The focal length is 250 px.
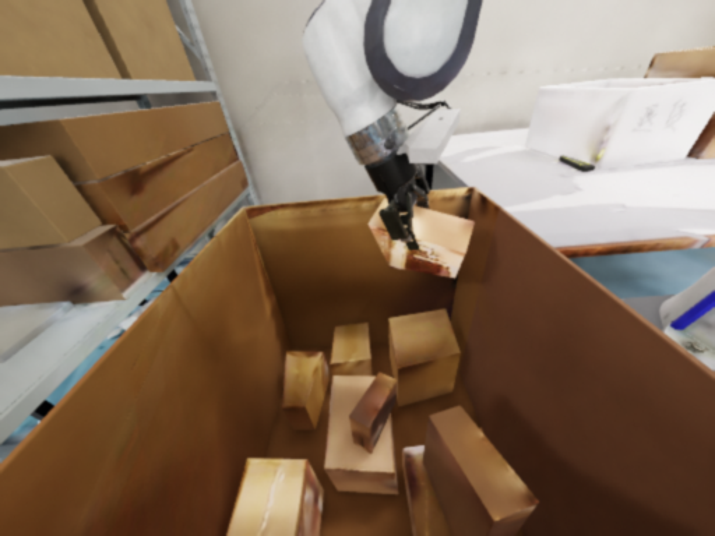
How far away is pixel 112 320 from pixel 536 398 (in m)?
0.973

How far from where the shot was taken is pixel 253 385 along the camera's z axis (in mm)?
621

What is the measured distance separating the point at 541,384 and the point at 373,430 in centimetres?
30.6

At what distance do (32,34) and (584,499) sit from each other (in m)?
1.354

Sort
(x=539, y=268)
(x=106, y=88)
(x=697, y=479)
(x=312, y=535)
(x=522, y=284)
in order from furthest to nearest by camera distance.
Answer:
(x=106, y=88) → (x=312, y=535) → (x=522, y=284) → (x=539, y=268) → (x=697, y=479)

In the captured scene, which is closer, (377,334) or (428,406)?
(428,406)

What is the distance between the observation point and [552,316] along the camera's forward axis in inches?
14.82

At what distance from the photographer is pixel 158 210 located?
0.834 metres

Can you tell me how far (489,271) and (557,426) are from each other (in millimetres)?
287

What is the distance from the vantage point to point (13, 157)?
619 mm

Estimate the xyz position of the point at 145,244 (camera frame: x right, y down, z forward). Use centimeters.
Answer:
(-63.0, -6.9, 75.7)

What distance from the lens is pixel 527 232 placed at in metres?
0.415

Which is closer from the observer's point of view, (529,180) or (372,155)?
(372,155)

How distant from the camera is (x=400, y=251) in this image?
0.488m

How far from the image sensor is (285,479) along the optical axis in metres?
0.464

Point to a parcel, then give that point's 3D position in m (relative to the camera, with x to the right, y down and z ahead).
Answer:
(475, 468), at (0.155, 0.264, 0.335)

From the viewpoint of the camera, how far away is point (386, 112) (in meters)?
0.336

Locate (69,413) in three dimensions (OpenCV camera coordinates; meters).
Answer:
(-0.276, 0.140, 0.243)
